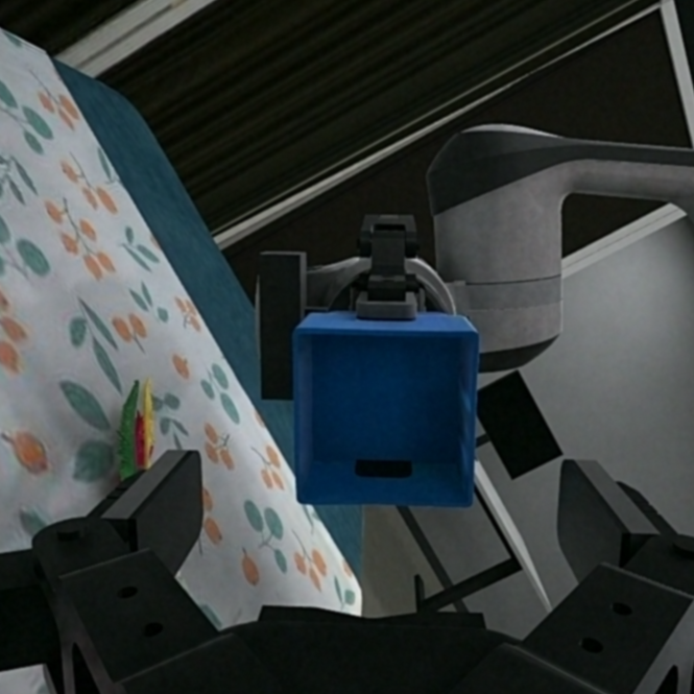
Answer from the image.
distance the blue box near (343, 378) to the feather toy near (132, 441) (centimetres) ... 21.0
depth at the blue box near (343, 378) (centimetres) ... 23.7
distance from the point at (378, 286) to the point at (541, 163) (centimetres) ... 25.1
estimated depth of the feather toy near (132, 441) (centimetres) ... 39.1
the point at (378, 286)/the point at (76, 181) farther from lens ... point at (76, 181)
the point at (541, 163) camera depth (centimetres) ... 41.3
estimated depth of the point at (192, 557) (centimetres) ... 43.2
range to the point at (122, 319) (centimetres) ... 50.8
